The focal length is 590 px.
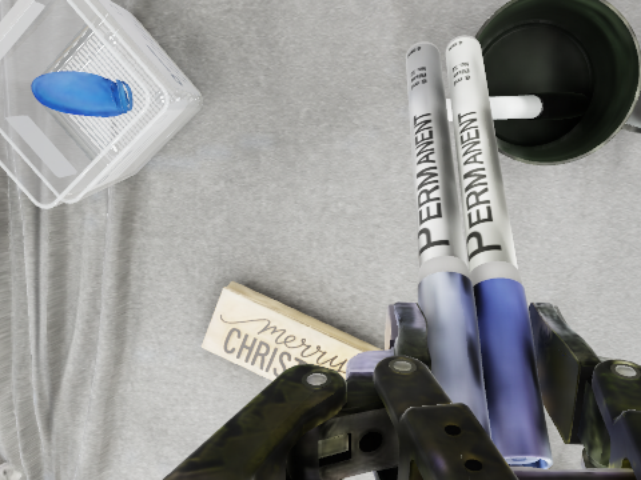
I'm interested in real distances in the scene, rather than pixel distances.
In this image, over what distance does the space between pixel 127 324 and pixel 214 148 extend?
0.160 metres

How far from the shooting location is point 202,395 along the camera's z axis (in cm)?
47.9

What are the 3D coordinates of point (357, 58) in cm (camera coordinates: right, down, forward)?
(2.5, -12.2, 39.6)

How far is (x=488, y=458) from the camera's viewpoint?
89 millimetres

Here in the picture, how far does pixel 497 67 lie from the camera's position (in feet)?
1.152

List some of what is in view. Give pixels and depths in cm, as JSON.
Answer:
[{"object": "white marker", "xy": [521, 104], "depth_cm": 29.5}, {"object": "pen", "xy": [428, 84], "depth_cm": 22.3}]

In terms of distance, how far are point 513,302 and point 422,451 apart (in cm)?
8.0

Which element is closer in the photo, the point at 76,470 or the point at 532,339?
the point at 532,339

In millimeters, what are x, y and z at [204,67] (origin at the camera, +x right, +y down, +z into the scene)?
(-81, -121, 421)

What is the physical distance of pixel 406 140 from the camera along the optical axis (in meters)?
0.402

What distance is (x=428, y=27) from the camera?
0.384 metres

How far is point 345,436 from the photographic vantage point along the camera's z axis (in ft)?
0.394

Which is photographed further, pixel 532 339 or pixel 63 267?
pixel 63 267

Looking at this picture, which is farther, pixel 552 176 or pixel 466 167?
pixel 552 176

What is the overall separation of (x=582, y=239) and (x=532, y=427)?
11.09 inches

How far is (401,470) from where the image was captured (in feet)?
0.349

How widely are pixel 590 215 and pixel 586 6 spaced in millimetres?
152

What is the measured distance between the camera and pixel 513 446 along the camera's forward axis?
14.0 centimetres
